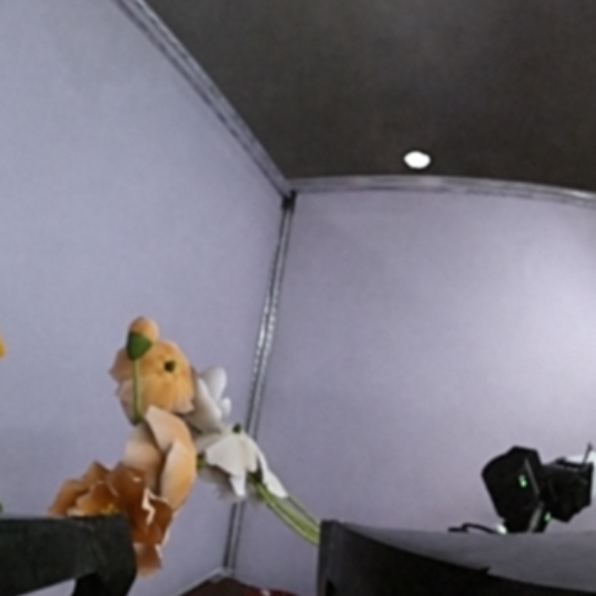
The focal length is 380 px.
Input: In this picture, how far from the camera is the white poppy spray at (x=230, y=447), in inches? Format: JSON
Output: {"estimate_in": 7.9}
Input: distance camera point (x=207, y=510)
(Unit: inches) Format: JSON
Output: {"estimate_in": 27.7}
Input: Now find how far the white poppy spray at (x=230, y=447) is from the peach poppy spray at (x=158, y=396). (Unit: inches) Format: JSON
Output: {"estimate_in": 2.1}
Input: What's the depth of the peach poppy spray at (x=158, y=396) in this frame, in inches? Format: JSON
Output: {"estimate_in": 6.9}
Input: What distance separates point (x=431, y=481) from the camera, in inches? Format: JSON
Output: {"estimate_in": 27.7}
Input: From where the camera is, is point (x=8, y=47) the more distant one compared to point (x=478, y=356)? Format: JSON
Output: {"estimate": false}
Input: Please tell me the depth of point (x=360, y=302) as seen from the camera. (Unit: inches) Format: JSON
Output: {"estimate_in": 34.5}
